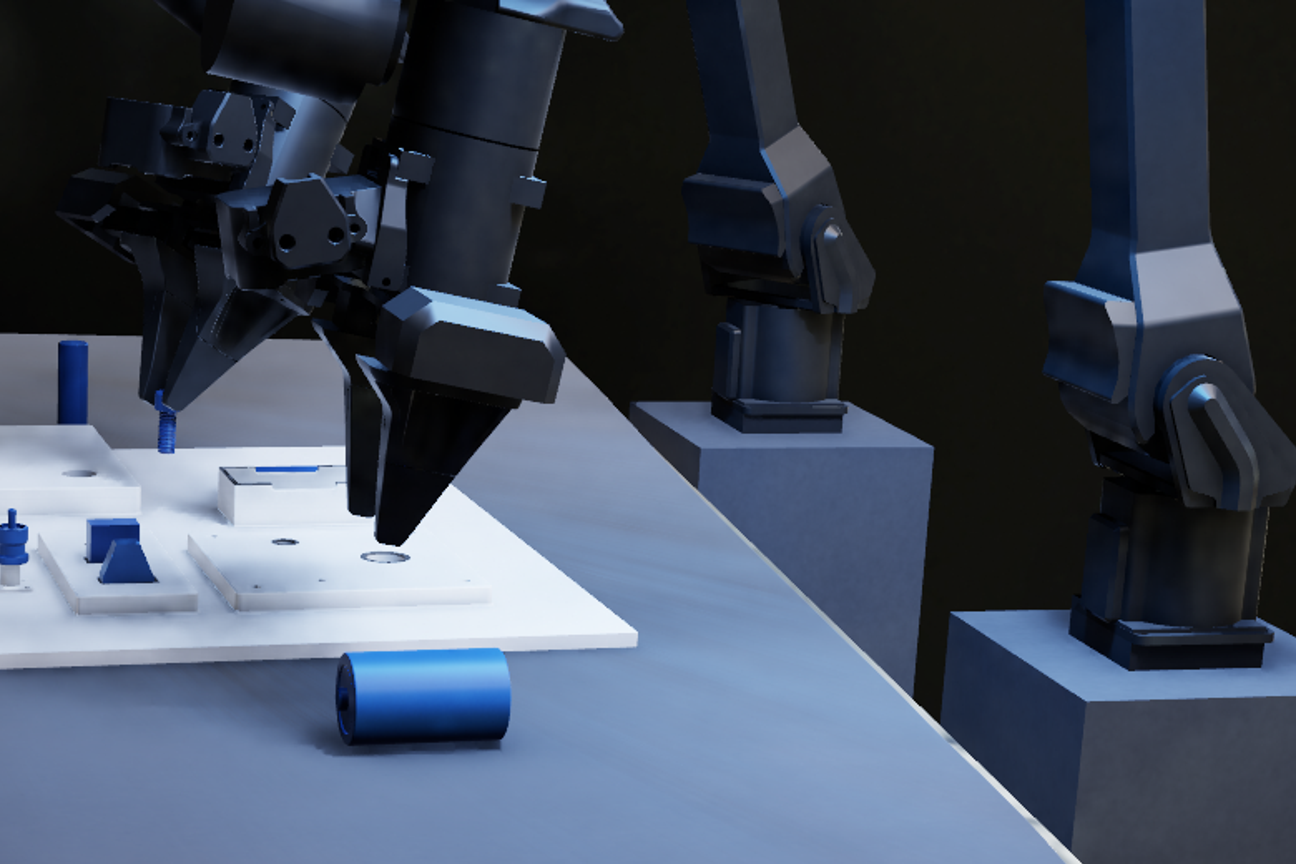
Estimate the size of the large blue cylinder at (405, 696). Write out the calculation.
True size ≈ 6.3 cm
Edges: (335, 699), (511, 693)
Size in pixels = √((511 - 335)² + (699 - 693)²) = 176 px
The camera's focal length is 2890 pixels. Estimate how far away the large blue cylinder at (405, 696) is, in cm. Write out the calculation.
Depth = focal length · true size / size in pixels = 2890 · 6.3 / 176 = 103.4 cm
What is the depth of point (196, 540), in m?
1.267
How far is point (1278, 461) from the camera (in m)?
1.170
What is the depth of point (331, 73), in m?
1.049
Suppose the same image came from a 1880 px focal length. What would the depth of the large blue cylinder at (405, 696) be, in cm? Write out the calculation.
Depth = focal length · true size / size in pixels = 1880 · 6.3 / 176 = 67.3 cm
